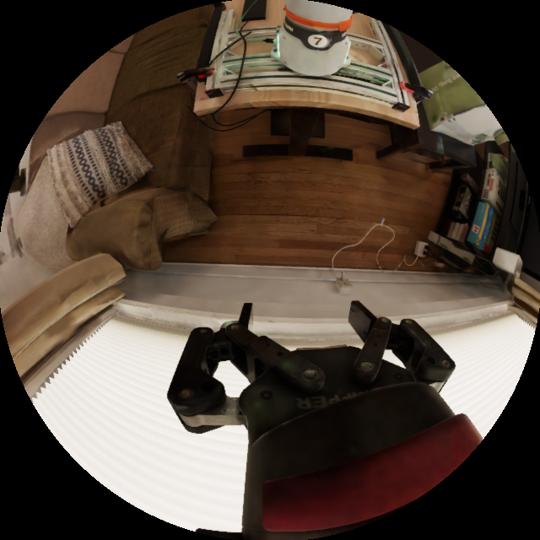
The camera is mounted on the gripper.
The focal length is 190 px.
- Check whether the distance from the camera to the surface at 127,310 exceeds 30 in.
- no
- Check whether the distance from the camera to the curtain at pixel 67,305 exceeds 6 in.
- yes
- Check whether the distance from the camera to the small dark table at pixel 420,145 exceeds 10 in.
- yes
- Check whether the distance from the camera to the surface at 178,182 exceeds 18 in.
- yes
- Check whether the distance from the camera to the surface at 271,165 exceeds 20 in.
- yes
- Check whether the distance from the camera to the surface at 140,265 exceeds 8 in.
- yes
